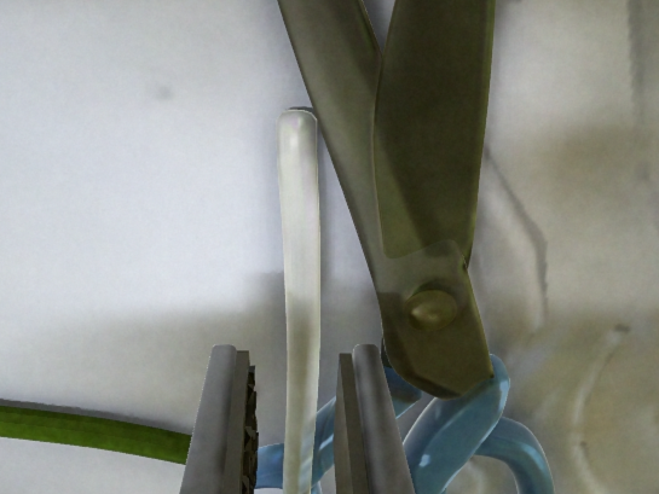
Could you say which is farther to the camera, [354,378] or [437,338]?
[437,338]

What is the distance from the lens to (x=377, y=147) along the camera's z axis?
9.2cm

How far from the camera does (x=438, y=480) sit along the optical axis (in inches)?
5.68

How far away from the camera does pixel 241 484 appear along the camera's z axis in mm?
76

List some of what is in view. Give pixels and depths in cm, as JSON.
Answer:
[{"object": "blue-handled scissors", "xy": [402, 115], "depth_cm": 8.9}, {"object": "white glue stick", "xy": [296, 178], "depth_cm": 9.6}, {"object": "green stem", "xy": [152, 445], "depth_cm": 14.0}]

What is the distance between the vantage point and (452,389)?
12.7 centimetres

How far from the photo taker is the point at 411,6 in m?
0.079

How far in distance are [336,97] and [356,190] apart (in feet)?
0.058

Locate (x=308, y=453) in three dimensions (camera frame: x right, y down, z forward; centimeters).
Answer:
(-0.5, 4.7, 13.3)

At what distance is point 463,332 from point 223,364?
5.1 centimetres

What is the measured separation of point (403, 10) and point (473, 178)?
3.0 cm

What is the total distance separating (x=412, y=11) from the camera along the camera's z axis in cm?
8.0

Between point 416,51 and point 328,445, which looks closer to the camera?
point 416,51

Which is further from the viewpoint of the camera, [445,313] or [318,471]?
[318,471]

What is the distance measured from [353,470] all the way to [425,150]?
0.049m

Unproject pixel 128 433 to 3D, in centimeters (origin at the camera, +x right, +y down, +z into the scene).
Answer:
(-4.9, 4.6, 13.9)

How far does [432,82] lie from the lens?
0.086m

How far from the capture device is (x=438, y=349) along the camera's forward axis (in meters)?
0.120
